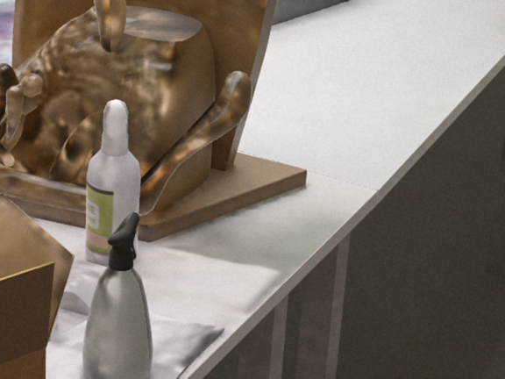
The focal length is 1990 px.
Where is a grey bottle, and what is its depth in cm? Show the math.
Position in the image: (131, 353)
Endpoints: (87, 322), (150, 322)
Apparent size = 150 − 87 = 63 px
Real size ≈ 7.5 cm
Distance = focal length × real size / apparent size = 1990 × 7.5 / 63 = 236.9 cm
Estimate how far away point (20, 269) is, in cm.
210.5
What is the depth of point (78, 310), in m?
2.504
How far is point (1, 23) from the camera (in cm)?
323.6
